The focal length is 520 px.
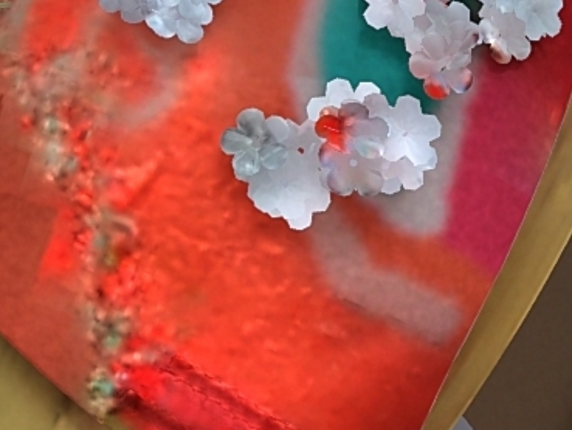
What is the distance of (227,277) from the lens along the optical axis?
0.568ft

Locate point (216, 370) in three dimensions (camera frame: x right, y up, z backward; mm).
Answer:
(-23, -53, -171)

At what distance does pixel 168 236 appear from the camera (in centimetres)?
17.0

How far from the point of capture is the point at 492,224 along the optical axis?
18.0 cm

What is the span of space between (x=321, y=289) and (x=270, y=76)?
0.239 feet

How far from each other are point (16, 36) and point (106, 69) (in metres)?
0.036

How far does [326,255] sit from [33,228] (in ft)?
0.330

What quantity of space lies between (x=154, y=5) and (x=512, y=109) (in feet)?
0.414

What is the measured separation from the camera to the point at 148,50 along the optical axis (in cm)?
16.2

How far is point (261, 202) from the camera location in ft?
0.543

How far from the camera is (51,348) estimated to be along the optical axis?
0.533ft

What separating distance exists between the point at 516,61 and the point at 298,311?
12.0 centimetres

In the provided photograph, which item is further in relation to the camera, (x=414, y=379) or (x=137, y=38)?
(x=414, y=379)

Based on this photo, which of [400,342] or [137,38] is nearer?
[137,38]

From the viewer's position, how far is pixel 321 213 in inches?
6.84

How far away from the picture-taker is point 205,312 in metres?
0.172

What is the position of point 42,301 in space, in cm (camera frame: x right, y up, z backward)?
(-8.3, -2.8, -16.3)

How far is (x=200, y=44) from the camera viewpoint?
0.164 m

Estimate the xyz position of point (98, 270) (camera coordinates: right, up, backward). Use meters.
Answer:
(-0.063, -0.018, -0.167)
